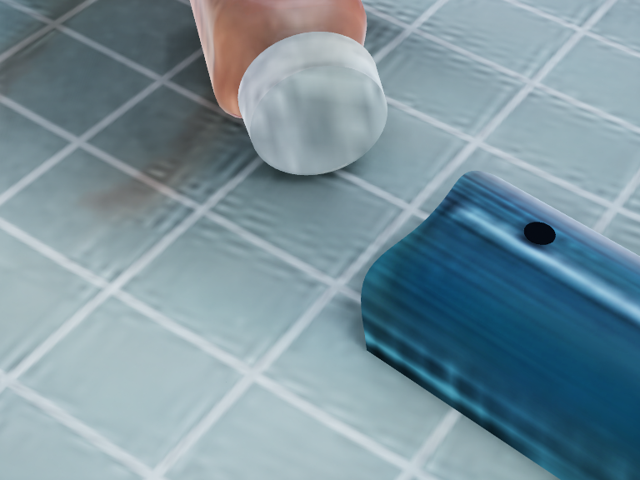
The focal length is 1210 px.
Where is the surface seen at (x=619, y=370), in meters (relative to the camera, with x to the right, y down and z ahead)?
(0.069, 0.030, 0.278)

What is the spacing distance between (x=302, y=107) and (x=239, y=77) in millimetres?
29

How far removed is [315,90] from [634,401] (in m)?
0.123

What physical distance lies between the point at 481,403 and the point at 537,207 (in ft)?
0.177

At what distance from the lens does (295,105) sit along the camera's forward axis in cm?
33.8

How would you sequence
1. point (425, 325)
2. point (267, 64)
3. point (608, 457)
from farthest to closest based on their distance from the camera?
point (267, 64) → point (425, 325) → point (608, 457)

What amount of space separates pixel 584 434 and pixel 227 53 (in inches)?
6.03

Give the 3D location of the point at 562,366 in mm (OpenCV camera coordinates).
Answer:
(56, 29, 282)

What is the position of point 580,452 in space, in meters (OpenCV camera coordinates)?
(0.061, 0.050, 0.282)

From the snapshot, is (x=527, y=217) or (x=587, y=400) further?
(x=527, y=217)

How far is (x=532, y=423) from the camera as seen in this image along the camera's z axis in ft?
0.946

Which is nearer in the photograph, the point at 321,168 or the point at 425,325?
the point at 425,325

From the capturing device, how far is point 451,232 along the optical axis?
301mm

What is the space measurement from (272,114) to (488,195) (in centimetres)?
6.8

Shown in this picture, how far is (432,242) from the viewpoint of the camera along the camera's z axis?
0.301m

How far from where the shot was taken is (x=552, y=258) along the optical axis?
295 millimetres

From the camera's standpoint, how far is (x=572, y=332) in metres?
0.284

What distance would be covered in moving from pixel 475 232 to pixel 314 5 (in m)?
0.092

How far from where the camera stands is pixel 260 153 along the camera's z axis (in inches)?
13.73

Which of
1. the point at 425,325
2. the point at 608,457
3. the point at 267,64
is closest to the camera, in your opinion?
the point at 608,457

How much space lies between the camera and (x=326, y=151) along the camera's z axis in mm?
353

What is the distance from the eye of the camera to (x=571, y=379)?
281 millimetres

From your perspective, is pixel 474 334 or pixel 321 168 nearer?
pixel 474 334
